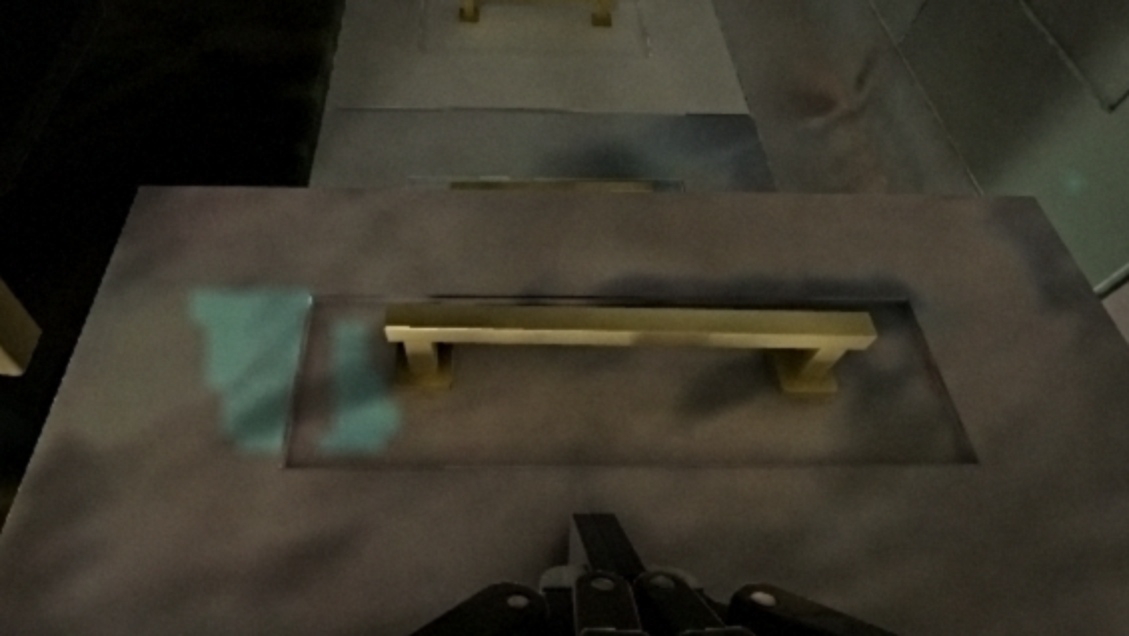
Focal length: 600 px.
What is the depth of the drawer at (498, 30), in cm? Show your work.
Physical size ≈ 37.0 cm
Edge pixels: (340, 29), (721, 33)
Apparent size = √((721 - 340)² + (33 - 29)²) = 381 px
Depth = focal length · physical size / apparent size = 600 · 37.0 / 381 = 58.3 cm
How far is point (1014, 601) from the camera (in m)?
0.170
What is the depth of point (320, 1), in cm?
60.4
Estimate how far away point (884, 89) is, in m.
0.518
